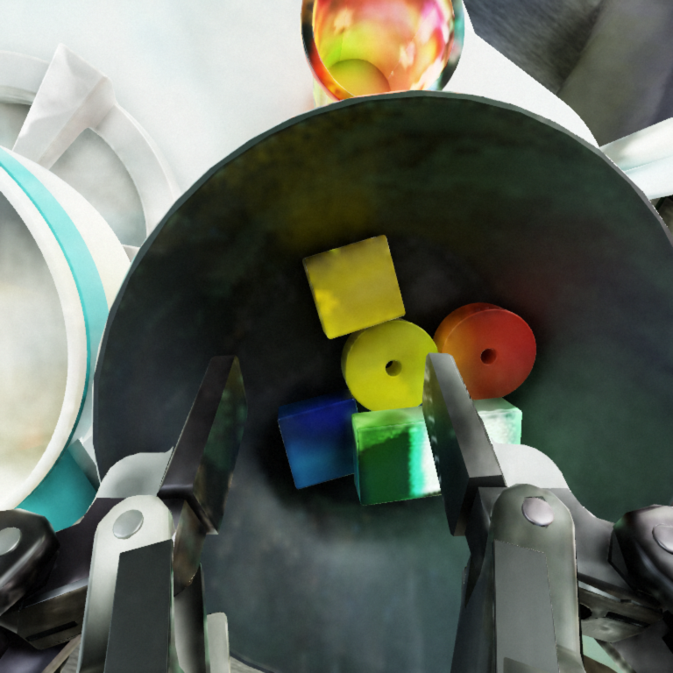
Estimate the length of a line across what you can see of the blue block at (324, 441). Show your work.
Actual size ≈ 3.2 cm
Endpoints: (313, 398), (334, 479)
Size in the image = sqrt((334 - 313)^2 + (479 - 398)^2) = 84 px
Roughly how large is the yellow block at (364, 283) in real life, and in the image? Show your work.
Actual size ≈ 3.1 cm
Endpoints: (313, 299), (395, 274)
Size in the image = sqrt((395 - 313)^2 + (299 - 274)^2) = 86 px
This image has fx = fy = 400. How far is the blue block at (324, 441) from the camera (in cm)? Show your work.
Depth = focal length * actual size / size in the image = 400 * 3.2 / 84 = 15.2 cm
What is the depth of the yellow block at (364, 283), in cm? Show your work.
Depth = focal length * actual size / size in the image = 400 * 3.1 / 86 = 14.4 cm
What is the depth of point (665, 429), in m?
0.13
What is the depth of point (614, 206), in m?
0.11
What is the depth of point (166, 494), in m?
0.07
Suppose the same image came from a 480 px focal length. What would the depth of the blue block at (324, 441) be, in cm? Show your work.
Depth = focal length * actual size / size in the image = 480 * 3.2 / 84 = 18.3 cm
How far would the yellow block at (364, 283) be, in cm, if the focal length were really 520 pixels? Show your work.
Depth = focal length * actual size / size in the image = 520 * 3.1 / 86 = 18.7 cm
